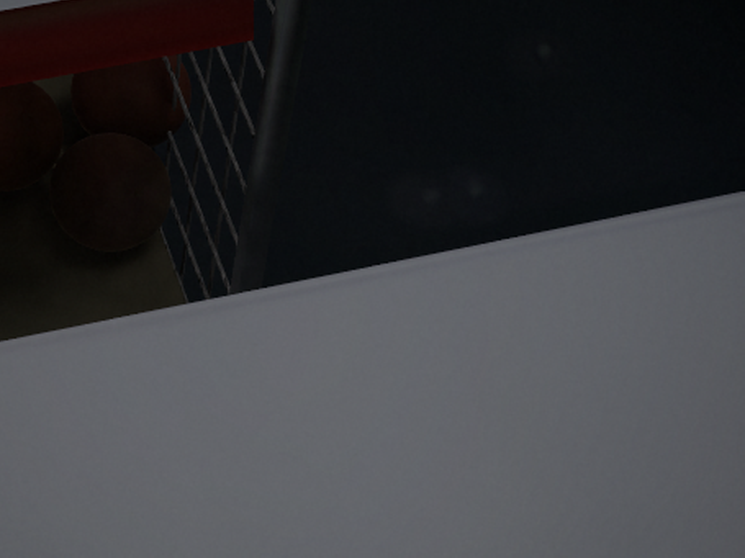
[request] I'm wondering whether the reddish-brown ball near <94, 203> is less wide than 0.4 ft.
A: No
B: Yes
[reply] B
